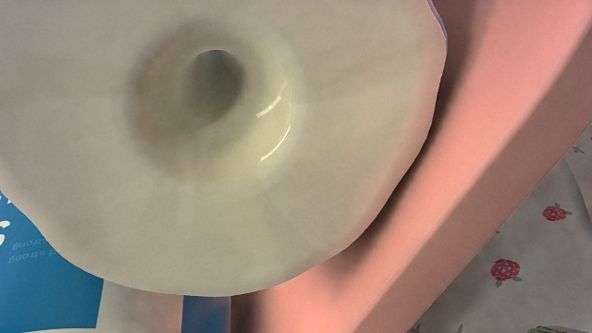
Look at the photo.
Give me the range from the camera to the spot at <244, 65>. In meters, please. 0.16 m
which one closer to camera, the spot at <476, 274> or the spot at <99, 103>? The spot at <99, 103>
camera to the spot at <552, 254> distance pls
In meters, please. 0.23 m
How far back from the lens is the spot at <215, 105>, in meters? 0.16 m
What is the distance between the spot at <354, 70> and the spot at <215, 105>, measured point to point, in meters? 0.04 m
